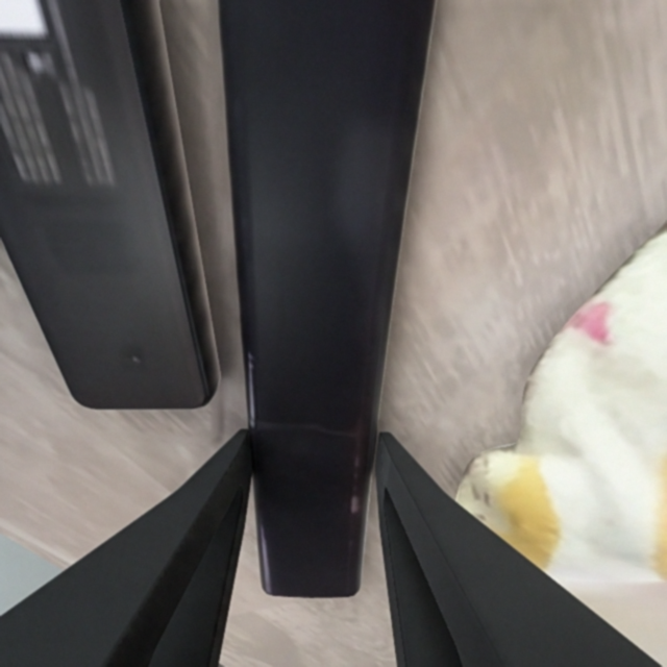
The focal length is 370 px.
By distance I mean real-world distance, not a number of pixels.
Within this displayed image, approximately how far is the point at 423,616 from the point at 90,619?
0.219ft

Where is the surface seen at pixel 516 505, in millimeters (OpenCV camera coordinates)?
(45, 42, 92)

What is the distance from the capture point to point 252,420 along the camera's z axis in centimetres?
9.8

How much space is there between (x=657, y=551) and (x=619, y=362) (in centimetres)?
3.6

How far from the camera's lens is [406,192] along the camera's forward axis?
0.242ft

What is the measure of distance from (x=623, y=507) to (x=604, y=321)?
36 millimetres

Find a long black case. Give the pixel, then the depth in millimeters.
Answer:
[320,158], 68 millimeters

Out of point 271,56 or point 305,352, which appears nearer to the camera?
point 271,56

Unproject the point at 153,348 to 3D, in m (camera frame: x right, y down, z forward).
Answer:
(-0.039, 0.003, 0.081)

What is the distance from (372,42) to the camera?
60mm

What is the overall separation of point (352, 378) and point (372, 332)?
13mm

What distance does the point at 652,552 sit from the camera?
7.1cm

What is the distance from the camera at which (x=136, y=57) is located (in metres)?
0.06

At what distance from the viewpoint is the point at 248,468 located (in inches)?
4.04

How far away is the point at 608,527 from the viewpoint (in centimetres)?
7.3

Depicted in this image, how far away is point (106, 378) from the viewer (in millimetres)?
85
